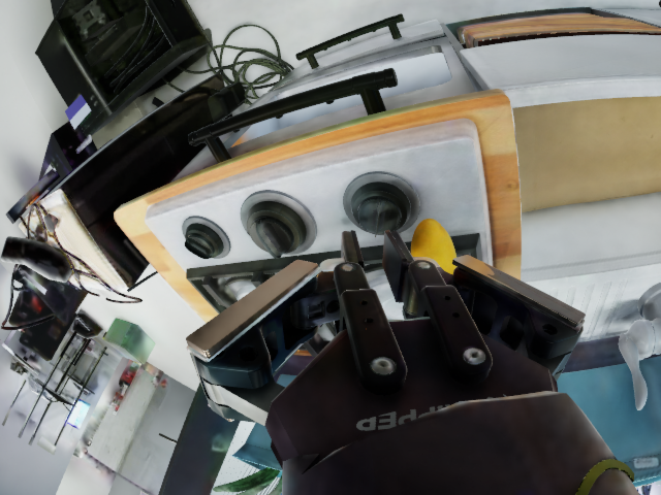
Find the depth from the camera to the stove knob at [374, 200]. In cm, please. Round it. 19
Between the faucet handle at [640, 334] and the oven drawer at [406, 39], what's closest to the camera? faucet handle
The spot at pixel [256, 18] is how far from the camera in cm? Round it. 62
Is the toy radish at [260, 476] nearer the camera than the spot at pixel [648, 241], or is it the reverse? spot at pixel [648, 241]
